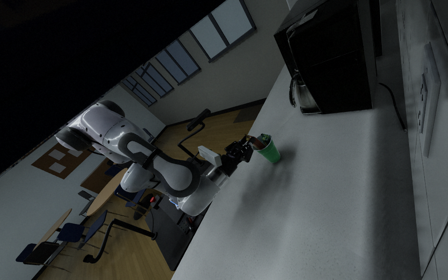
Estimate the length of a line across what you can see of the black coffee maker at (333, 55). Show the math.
Physical size ~ 29.7 cm
Endpoints: (294, 60), (374, 51)
Size in the image = sqrt((374 - 294)**2 + (60 - 51)**2) = 81 px
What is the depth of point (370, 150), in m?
0.459
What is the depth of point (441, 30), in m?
0.131
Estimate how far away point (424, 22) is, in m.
0.189
